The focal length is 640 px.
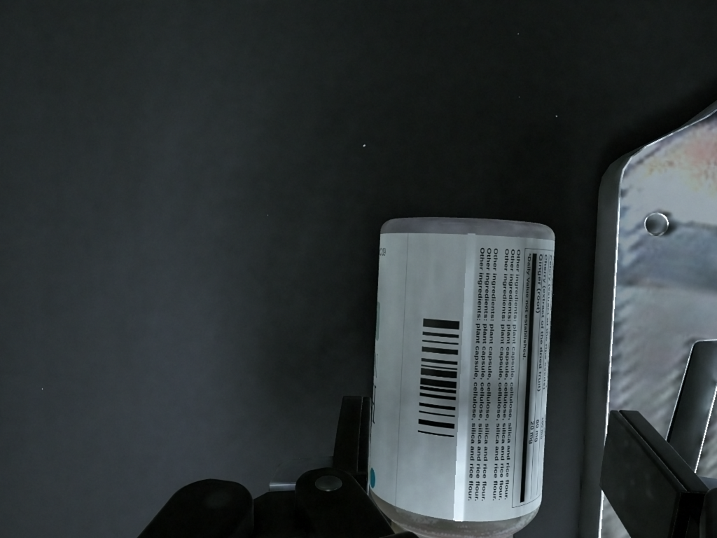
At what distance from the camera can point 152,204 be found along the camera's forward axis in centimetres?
21.3

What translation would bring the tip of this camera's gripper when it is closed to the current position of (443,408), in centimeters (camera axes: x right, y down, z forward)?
(-1.0, -0.5, 0.1)

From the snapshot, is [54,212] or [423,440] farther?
[54,212]

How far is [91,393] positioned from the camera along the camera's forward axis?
0.215m

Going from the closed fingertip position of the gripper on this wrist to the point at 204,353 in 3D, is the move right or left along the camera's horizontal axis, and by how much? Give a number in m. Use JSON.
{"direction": "left", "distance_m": 0.083}

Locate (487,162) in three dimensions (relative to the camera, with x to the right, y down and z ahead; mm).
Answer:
(43, -35, 211)

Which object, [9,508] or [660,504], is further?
[9,508]

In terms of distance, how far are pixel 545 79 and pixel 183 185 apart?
125 millimetres

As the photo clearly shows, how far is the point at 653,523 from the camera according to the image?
0.129m

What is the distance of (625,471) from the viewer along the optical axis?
0.144 m

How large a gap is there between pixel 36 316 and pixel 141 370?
40 mm

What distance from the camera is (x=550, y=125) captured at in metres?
0.210

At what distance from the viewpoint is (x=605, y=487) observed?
6.11 inches

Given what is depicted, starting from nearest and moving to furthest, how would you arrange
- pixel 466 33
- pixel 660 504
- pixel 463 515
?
pixel 660 504 → pixel 463 515 → pixel 466 33

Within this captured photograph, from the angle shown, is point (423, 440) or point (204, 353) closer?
point (423, 440)

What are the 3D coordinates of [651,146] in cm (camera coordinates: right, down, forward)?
(8.8, -3.7, 19.1)

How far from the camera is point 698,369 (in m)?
0.204

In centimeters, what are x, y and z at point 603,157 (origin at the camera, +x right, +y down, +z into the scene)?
(8.0, -3.7, 21.0)

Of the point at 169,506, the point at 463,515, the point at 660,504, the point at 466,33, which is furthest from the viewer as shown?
the point at 466,33

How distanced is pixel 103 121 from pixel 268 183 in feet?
0.194

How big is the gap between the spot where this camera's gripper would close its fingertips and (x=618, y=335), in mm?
59

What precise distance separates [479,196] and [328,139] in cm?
5.4

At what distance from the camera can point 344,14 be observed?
0.692 ft

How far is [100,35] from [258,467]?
0.503 ft

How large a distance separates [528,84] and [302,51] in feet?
0.248

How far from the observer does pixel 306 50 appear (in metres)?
0.211

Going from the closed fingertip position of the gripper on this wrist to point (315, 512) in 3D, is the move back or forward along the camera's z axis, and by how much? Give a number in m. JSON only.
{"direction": "back", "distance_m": 0.058}
